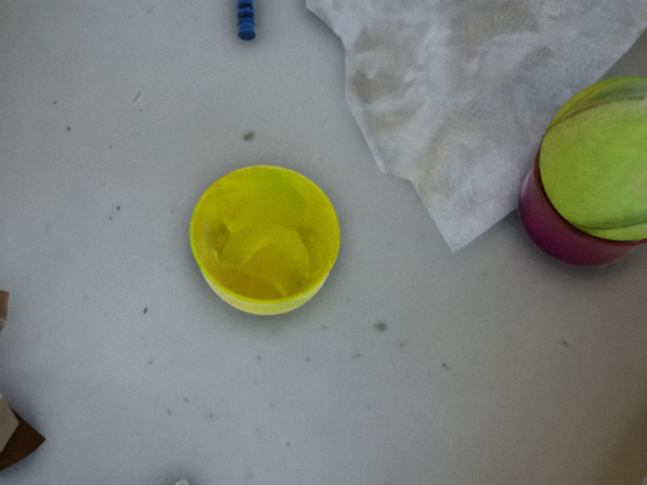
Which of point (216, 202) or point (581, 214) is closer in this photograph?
point (581, 214)

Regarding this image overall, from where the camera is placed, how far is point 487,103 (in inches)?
13.08

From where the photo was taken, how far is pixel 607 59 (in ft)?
1.078

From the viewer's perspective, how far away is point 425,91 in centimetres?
34.2

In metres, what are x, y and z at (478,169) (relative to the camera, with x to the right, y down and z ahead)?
(0.069, -0.032, 0.328)

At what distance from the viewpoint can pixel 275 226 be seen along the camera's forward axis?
318 millimetres

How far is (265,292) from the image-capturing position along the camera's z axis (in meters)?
0.305

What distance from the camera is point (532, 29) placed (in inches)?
13.24

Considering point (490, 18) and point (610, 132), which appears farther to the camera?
point (490, 18)

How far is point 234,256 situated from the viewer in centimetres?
31.1

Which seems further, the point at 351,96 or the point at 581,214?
the point at 351,96

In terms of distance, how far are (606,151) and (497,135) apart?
0.079m

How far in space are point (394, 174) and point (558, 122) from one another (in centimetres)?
8.2

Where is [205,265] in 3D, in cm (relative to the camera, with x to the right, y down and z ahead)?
(-4.7, 0.9, 29.6)

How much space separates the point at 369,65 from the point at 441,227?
0.291 ft

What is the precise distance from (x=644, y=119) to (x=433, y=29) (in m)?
0.129

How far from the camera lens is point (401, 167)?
335 millimetres
